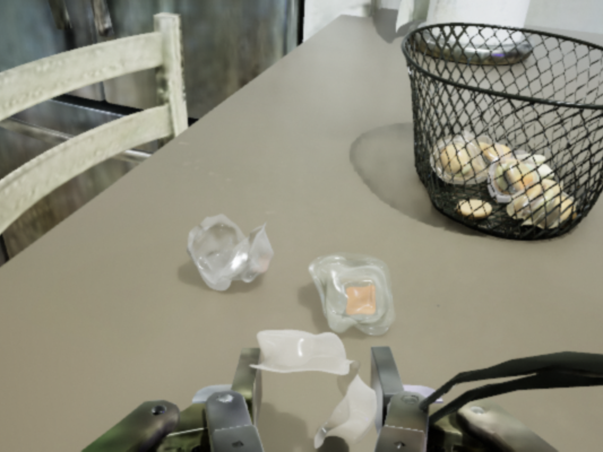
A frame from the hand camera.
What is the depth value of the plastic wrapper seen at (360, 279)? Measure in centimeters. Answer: 28.6 cm
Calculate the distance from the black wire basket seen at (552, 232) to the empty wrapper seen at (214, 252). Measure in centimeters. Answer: 23.3 cm
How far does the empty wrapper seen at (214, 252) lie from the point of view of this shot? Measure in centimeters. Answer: 34.4 cm
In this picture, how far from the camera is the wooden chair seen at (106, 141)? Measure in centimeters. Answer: 72.0 cm
